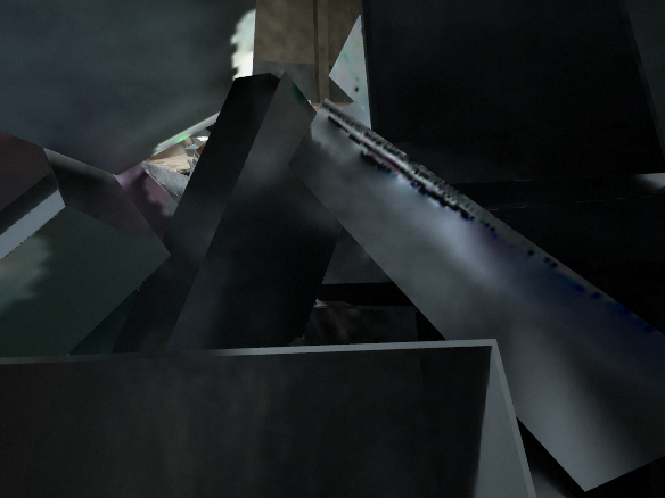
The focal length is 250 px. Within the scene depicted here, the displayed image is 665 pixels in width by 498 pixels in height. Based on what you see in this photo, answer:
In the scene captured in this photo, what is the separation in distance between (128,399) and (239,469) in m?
0.044

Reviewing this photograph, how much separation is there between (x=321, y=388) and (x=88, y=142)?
19.0 centimetres

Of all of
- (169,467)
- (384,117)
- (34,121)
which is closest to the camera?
(169,467)

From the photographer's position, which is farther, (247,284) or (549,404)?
(247,284)

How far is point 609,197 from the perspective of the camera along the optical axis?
191 mm

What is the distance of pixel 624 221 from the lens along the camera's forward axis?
139 mm

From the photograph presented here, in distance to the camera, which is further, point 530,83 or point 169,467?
point 530,83

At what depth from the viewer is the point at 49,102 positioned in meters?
0.114

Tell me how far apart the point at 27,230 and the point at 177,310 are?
0.557 feet

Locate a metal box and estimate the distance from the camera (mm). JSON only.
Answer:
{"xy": [590, 413], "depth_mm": 77}

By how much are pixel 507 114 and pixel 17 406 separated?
0.275 m

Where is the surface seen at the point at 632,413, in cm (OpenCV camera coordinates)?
(8.8, 4.8, 7.2)

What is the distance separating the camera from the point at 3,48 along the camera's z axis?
0.280 feet

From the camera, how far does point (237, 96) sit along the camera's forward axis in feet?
0.573

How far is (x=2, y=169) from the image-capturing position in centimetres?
22.3

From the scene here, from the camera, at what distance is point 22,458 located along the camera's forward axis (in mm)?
83

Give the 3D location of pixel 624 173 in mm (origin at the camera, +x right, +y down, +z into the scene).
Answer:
(178, -47, 144)

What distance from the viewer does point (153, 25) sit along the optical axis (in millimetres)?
108
